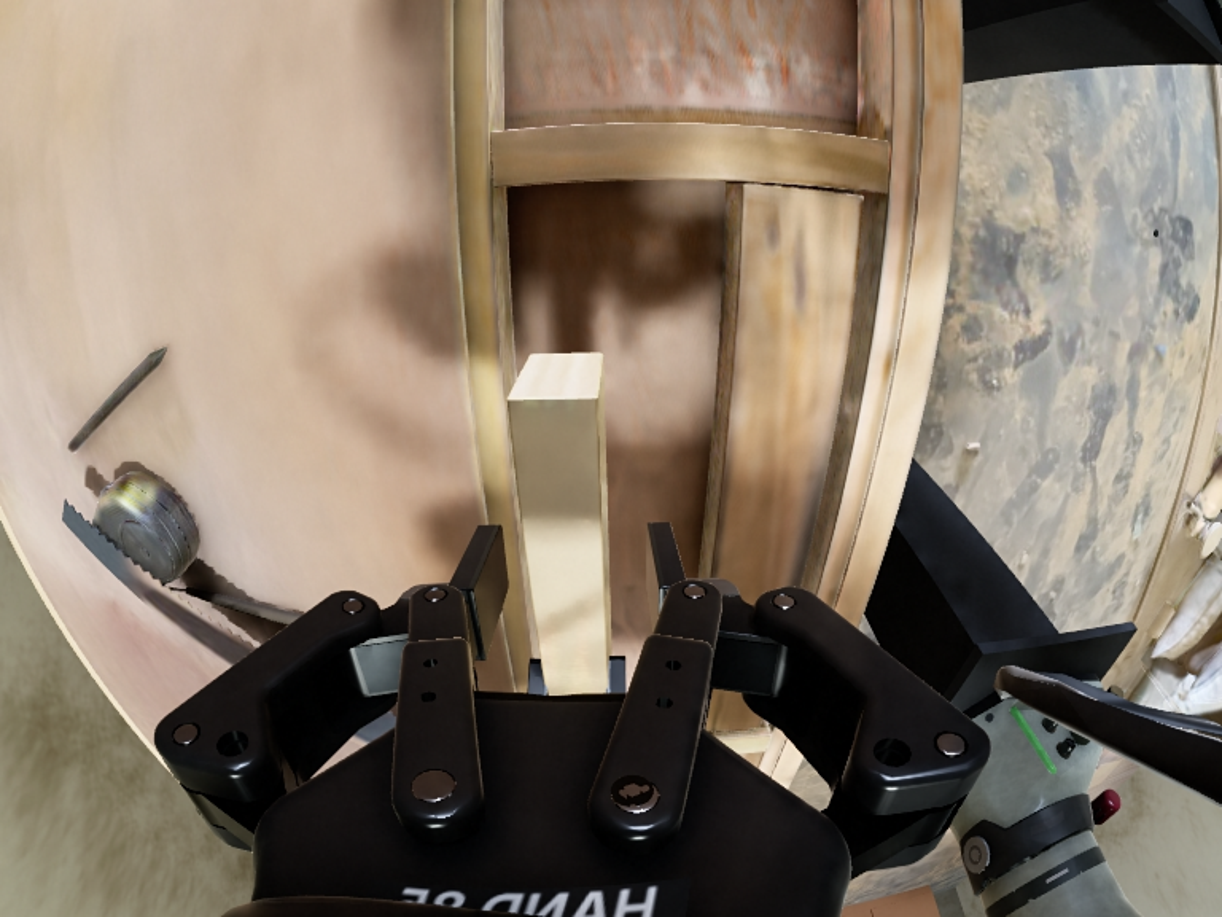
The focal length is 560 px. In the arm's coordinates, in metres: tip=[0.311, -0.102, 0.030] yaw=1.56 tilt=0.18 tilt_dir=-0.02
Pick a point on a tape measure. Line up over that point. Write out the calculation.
Tape measure: pixel (145, 500)
Spot straight below the gripper: (578, 511)
Gap right in the image ≈ -0.251 m
Gap up in the image ≈ -0.029 m
Image right, in the arm's axes = (cos(yaw), sin(yaw)) = (cos(1.56), sin(1.56)) = (0.011, 1.000)
Image up, in the arm's axes = (-sin(yaw), cos(yaw)) = (-1.000, 0.011)
Move = gap right · image right + gap up · image up = -0.251 · (0.011, 1.000) + (-0.029) · (-1.000, 0.011) = (0.026, -0.251) m
Goal = tip + move = (0.311, -0.102) + (0.026, -0.251) = (0.337, -0.353) m
Distance to move = √(0.026² + (-0.251)²) = 0.252 m
Lined up already (within 0.02 m)? 0.252 ≥ 0.02, so no
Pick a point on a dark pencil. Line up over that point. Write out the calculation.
Dark pencil: pixel (137, 379)
Spot straight below the gripper: (578, 511)
Gap right in the image ≈ -0.237 m
Gap up in the image ≈ 0.037 m
Image right, in the arm's axes = (cos(yaw), sin(yaw)) = (cos(1.56), sin(1.56)) = (0.011, 1.000)
Image up, in the arm's axes = (-sin(yaw), cos(yaw)) = (-1.000, 0.011)
Move = gap right · image right + gap up · image up = -0.237 · (0.011, 1.000) + 0.037 · (-1.000, 0.011) = (-0.040, -0.237) m
Goal = tip + move = (0.311, -0.102) + (-0.040, -0.237) = (0.271, -0.339) m
Distance to move = √((-0.040)² + (-0.237)²) = 0.240 m
Lined up already (within 0.02 m)? 0.240 ≥ 0.02, so no
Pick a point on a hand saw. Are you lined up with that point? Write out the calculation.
Hand saw: pixel (174, 607)
Spot straight below the gripper: (578, 511)
Gap right in the image ≈ -0.255 m
Gap up in the image ≈ -0.097 m
Image right, in the arm's axes = (cos(yaw), sin(yaw)) = (cos(1.56), sin(1.56)) = (0.011, 1.000)
Image up, in the arm's axes = (-sin(yaw), cos(yaw)) = (-1.000, 0.011)
Move = gap right · image right + gap up · image up = -0.255 · (0.011, 1.000) + (-0.097) · (-1.000, 0.011) = (0.094, -0.256) m
Goal = tip + move = (0.311, -0.102) + (0.094, -0.256) = (0.405, -0.358) m
Distance to move = √(0.094² + (-0.256)²) = 0.273 m
Lined up (within 0.02 m)? 0.273 ≥ 0.02, so no
